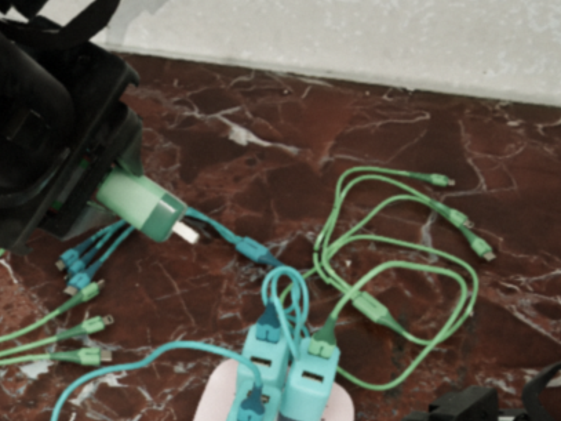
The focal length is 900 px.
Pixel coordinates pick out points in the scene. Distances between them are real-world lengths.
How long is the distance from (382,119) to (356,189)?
4.06 inches

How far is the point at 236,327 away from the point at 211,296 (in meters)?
0.034

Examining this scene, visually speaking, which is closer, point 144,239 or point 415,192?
point 144,239

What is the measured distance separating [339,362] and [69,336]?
0.627ft

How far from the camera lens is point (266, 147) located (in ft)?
2.597

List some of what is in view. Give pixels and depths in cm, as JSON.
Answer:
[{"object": "green charging cable", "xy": [481, 247], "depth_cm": 72.8}, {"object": "teal plug", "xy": [314, 367], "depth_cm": 53.7}, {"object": "teal charging cable", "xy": [261, 254], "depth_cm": 68.5}, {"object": "green plug", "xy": [123, 187], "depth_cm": 50.5}]

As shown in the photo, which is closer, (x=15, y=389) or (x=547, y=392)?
(x=15, y=389)

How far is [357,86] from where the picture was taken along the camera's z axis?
2.859ft

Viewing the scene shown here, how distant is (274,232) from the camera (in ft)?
2.361

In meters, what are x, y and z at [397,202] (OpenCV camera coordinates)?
(0.100, -0.007, 0.765)

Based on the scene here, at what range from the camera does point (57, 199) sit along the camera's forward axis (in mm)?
415

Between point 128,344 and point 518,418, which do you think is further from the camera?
point 128,344

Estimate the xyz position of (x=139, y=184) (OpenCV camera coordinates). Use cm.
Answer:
(-7.9, -1.5, 50.5)

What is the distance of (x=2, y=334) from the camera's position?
61.4cm

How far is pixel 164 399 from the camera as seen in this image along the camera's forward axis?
596mm

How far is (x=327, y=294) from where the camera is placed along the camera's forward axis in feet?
2.234

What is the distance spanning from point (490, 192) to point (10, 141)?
508mm

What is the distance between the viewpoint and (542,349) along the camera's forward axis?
2.204 feet
